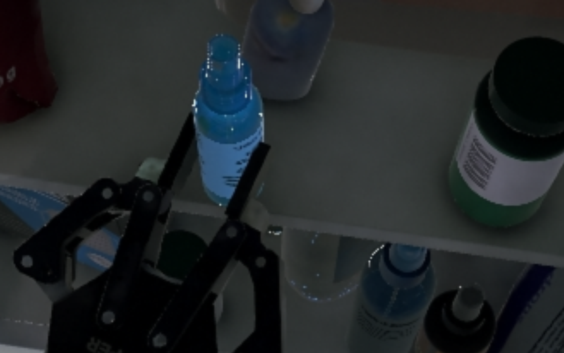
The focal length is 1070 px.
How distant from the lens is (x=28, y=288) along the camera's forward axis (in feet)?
2.574

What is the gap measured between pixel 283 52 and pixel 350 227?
94mm

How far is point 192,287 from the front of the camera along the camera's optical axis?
1.567 ft

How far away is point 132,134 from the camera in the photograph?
557 mm

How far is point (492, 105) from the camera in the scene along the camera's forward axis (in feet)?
1.500

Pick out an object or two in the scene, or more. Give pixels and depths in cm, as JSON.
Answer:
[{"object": "small bottle", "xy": [271, 43], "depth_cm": 51.2}]

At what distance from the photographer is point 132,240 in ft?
1.590

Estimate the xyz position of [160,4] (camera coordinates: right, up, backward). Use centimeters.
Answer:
(-6.7, 9.5, -59.2)

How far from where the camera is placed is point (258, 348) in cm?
47.3

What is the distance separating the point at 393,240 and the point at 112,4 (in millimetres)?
202

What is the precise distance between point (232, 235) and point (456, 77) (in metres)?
0.167

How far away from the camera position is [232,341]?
769 mm

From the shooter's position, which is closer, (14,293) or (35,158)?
(35,158)

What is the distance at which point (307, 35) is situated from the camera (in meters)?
0.502

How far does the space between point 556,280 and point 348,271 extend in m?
0.138

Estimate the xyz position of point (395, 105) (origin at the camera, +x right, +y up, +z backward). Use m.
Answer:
(0.060, 0.038, -0.566)
